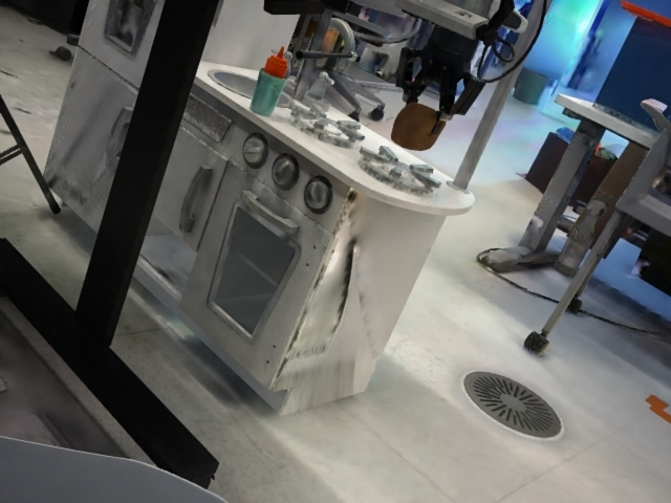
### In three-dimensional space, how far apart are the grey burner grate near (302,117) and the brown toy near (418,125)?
~27 cm

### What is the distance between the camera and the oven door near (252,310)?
~133 cm

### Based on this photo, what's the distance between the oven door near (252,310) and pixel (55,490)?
~94 cm

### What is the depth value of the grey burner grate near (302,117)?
~138 cm

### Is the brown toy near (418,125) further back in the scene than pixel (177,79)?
yes

